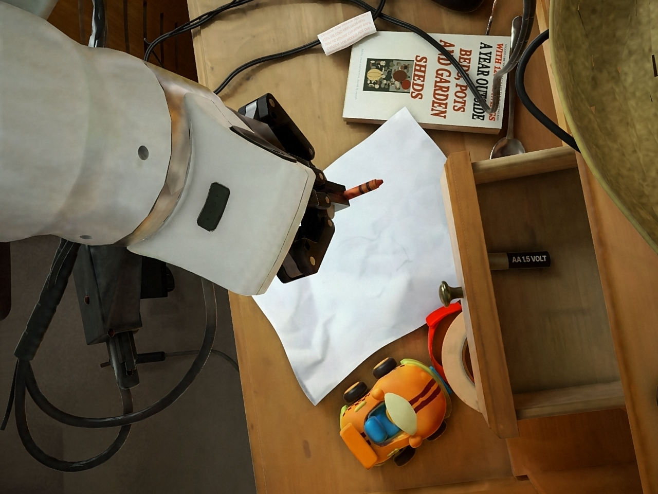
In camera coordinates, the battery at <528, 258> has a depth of 466 millimetres.
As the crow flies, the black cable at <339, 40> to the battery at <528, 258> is 349 millimetres.
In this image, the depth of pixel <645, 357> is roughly 272 millimetres.
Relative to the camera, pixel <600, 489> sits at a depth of 535 millimetres.
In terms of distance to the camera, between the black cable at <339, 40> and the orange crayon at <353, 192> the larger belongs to the black cable.
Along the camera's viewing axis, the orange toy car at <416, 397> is 588 millimetres out.
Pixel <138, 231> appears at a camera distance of 249 millimetres.
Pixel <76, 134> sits 198 millimetres from the camera.
